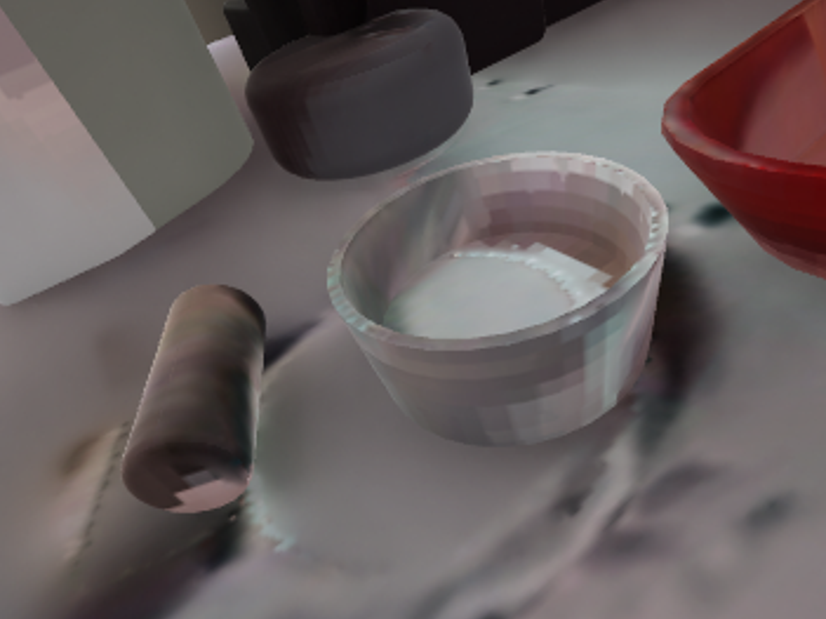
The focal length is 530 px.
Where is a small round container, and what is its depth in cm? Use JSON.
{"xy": [483, 356], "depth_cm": 6.2}
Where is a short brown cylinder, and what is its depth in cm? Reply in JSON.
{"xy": [182, 436], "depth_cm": 7.0}
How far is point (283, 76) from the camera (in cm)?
14.2
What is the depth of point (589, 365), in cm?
6.7
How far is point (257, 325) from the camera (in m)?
0.097
